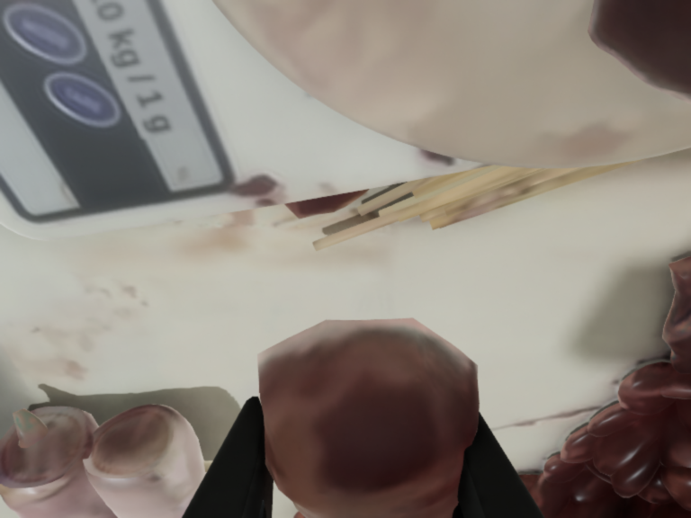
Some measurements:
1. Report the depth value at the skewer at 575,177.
Roughly 19.1 cm
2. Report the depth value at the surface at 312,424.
Roughly 9.6 cm
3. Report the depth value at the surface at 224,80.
Roughly 15.3 cm
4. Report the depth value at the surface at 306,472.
Roughly 9.8 cm
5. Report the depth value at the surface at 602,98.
Roughly 13.6 cm
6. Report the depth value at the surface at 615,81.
Roughly 13.4 cm
